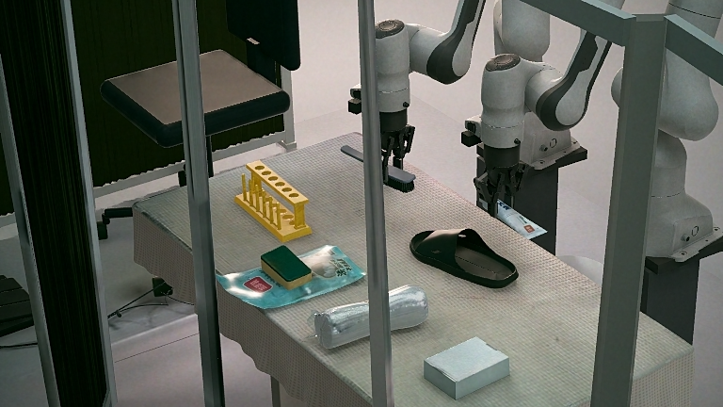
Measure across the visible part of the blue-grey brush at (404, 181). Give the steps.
True span ≈ 5.8 cm
Edges: (389, 175), (414, 186)
Span in pixels = √((414 - 389)² + (186 - 175)²) = 27 px
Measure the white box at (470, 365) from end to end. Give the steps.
True span ≈ 14.4 cm
Edges: (432, 383), (501, 352)
Span in pixels = √((501 - 432)² + (383 - 352)²) = 76 px
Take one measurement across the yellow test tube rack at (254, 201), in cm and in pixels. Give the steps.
True span ≈ 11.2 cm
Edges: (258, 222), (290, 185)
Span in pixels = √((290 - 258)² + (222 - 185)²) = 49 px
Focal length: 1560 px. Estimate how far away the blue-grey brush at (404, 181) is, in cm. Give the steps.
Distance = focal length × true span / span in pixels = 1560 × 5.8 / 27 = 335.1 cm
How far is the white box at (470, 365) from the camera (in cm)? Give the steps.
Distance = focal length × true span / span in pixels = 1560 × 14.4 / 76 = 295.6 cm
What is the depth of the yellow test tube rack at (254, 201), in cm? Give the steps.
Distance = focal length × true span / span in pixels = 1560 × 11.2 / 49 = 356.6 cm
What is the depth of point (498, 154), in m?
3.168
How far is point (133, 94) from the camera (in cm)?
462.5
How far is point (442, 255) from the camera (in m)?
3.274
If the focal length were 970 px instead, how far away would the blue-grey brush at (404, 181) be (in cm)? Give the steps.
Distance = focal length × true span / span in pixels = 970 × 5.8 / 27 = 208.4 cm
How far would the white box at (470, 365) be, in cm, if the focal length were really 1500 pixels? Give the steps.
Distance = focal length × true span / span in pixels = 1500 × 14.4 / 76 = 284.2 cm
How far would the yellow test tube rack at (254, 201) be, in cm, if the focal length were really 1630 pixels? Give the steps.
Distance = focal length × true span / span in pixels = 1630 × 11.2 / 49 = 372.6 cm
